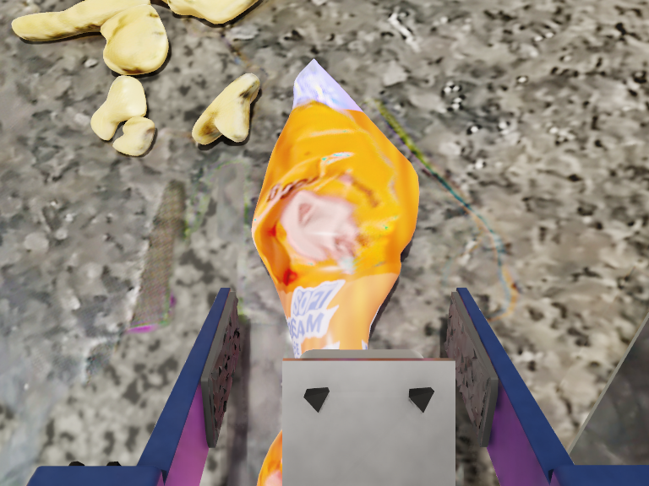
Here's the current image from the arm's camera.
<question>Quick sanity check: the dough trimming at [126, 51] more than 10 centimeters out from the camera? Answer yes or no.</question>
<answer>yes</answer>
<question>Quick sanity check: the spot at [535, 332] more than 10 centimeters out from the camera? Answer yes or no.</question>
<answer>yes</answer>
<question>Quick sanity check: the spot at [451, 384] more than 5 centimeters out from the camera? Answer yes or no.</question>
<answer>yes</answer>
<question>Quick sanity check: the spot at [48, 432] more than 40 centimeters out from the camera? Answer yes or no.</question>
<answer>no</answer>
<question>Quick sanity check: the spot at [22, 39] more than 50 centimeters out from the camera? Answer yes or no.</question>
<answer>no</answer>
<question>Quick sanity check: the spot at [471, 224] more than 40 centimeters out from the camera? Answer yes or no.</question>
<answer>no</answer>
